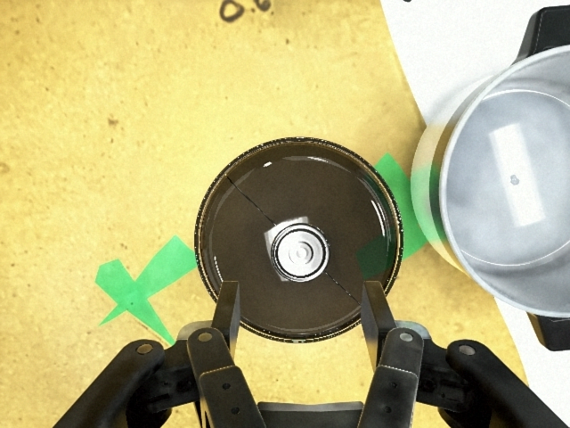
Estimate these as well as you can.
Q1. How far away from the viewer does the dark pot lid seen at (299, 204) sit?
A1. 240 millimeters

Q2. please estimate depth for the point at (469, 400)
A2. 141 millimeters

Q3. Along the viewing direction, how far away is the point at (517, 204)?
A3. 254 millimeters

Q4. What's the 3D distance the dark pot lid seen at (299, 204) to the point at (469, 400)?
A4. 130 millimeters

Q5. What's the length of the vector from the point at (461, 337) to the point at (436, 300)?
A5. 29 millimeters

